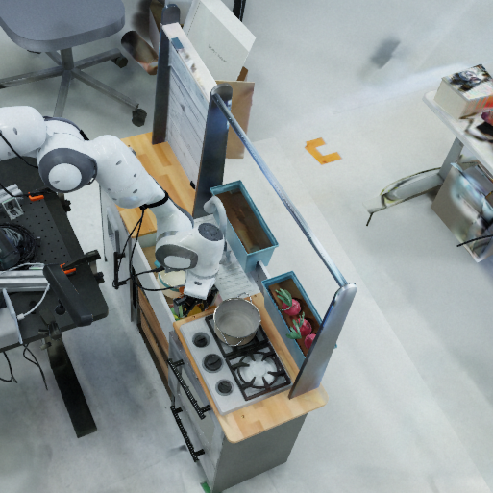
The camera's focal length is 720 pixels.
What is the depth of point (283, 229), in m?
3.03
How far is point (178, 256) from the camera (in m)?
1.85
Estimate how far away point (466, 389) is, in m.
2.73
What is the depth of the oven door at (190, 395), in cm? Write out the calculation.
True size ≈ 33.8 cm
Edge pixels: (168, 351), (220, 455)
Size in pixels = sqrt((220 - 168)^2 + (455 - 351)^2) = 116 px
Depth = focal length * true size / size in pixels = 720 * 33.8 / 116 = 209.8 cm
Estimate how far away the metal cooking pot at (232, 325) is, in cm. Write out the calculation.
True size ≈ 13.1 cm
Edge pixels: (215, 331), (258, 310)
Size in pixels = sqrt((258 - 215)^2 + (331 - 310)^2) = 48 px
Depth = focal length * true size / size in pixels = 720 * 13.1 / 48 = 196.5 cm
